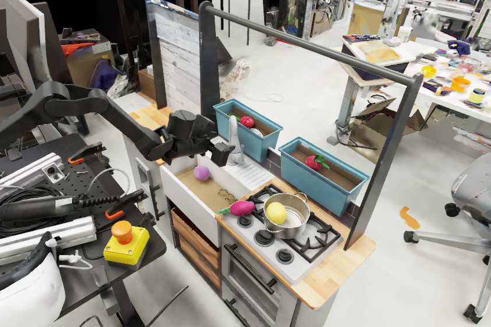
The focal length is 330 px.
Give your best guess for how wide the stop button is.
83 millimetres
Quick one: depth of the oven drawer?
1233 millimetres
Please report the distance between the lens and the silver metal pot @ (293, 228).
866 millimetres
